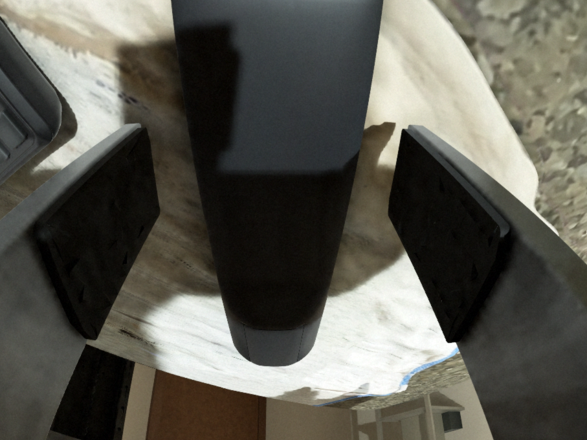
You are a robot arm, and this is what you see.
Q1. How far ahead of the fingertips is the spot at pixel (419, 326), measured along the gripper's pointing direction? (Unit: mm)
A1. 45

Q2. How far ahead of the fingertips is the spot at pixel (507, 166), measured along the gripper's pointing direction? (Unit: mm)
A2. 14

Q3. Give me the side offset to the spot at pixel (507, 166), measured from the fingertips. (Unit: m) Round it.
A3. 0.08 to the right

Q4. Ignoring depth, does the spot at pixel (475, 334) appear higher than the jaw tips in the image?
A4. no

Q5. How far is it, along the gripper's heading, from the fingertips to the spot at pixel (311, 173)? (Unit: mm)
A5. 5

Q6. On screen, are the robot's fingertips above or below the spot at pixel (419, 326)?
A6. above

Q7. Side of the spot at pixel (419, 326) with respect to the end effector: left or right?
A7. right

